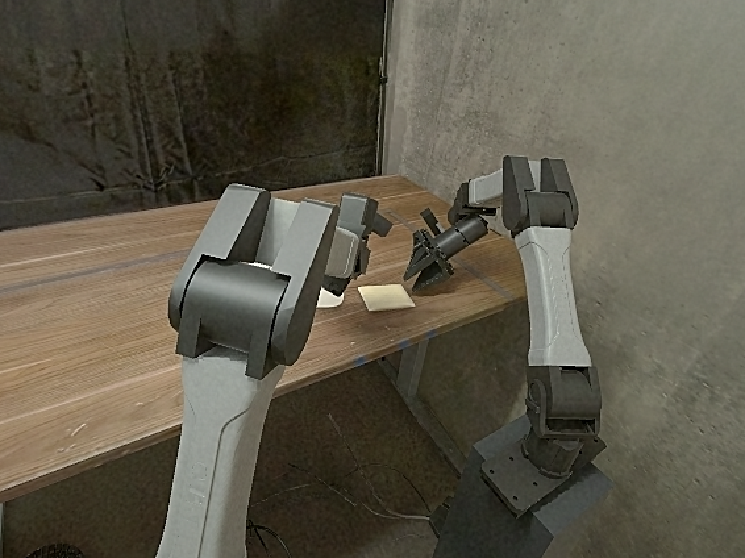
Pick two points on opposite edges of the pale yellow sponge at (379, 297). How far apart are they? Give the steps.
Actual span ≈ 10.1 cm
Endpoints: (363, 298), (409, 296)
Apparent span = √((409 - 363)² + (298 - 296)²) = 46 px
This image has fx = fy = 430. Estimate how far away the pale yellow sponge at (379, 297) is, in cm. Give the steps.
Depth = focal length · actual span / apparent span = 430 · 10.1 / 46 = 94.4 cm
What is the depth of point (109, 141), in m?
1.075
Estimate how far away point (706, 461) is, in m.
0.880
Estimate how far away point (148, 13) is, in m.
1.001
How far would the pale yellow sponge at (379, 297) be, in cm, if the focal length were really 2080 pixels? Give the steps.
Depth = focal length · actual span / apparent span = 2080 · 10.1 / 46 = 456.7 cm
